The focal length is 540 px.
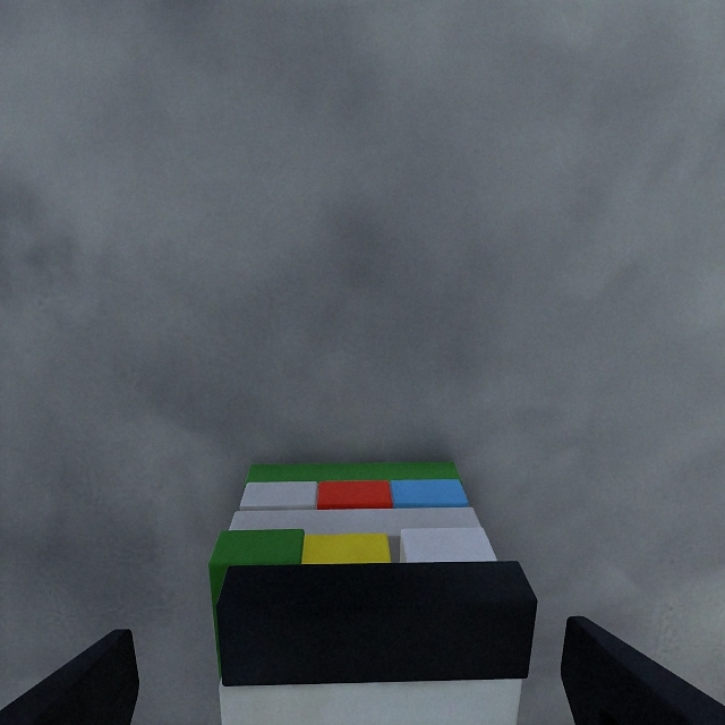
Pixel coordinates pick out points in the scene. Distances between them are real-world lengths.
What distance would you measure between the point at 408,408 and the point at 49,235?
0.292 feet

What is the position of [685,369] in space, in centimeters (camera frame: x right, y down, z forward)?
(7.9, 0.2, 13.2)

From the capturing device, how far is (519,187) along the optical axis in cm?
11.8

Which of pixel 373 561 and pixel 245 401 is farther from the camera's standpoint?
pixel 245 401

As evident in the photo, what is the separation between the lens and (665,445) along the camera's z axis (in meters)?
0.14

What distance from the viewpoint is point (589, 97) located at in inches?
4.45

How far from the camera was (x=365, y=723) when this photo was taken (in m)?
0.09

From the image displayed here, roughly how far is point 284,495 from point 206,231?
60mm

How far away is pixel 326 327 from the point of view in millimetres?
125

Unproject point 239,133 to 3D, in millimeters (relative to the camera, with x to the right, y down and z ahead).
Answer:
(-26, -48, 112)

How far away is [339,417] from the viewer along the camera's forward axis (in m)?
0.13

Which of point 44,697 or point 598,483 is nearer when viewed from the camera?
point 44,697

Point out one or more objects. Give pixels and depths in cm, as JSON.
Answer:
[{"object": "blue block", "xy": [404, 494], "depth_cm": 11.9}, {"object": "red block", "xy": [348, 499], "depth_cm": 11.7}, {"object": "black block", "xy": [454, 642], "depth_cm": 8.8}, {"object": "white block", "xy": [455, 539], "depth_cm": 10.1}]

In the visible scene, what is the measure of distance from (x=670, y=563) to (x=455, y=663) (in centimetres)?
9.1

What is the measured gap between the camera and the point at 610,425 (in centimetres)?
13.5

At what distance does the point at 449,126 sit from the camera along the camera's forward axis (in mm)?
113

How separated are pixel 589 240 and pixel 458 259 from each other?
30 millimetres

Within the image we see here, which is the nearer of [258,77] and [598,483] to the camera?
[258,77]
